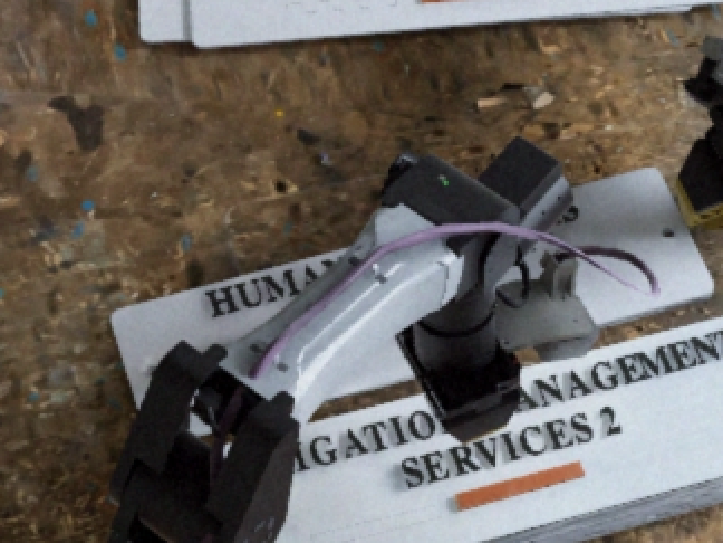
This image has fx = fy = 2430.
So which is further, the spot at (480, 327) or the spot at (454, 10)?
Answer:
The farther one is the spot at (454, 10).
So which is further, the spot at (126, 452) or the spot at (697, 208)?
Answer:
The farther one is the spot at (697, 208).
So which is further, the spot at (630, 389) or the spot at (210, 506)?
Answer:
The farther one is the spot at (630, 389).
Estimate the distance that separates the spot at (454, 10) and the spot at (630, 389). I need it in feet.
Answer:
Somewhere around 1.4 feet.
